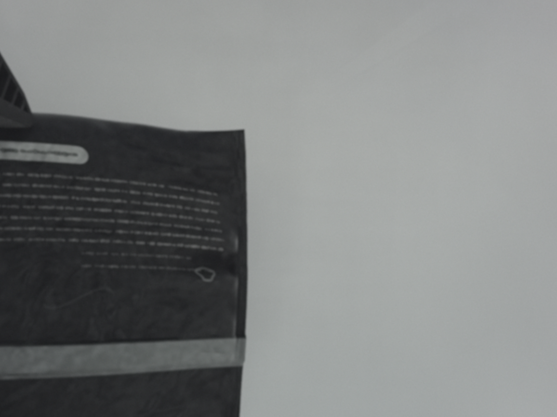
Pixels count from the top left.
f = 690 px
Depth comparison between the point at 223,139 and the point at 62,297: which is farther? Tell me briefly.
Farther: the point at 223,139
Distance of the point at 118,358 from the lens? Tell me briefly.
Somewhere near 16.5 centimetres.
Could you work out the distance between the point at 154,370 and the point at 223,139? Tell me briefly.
Just about 6.5 centimetres.
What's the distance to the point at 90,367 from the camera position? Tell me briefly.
Its depth is about 16.3 centimetres.
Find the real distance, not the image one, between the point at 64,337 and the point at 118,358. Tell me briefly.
I get 1.4 centimetres.
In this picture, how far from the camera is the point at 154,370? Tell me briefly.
I'd say 17.2 centimetres.
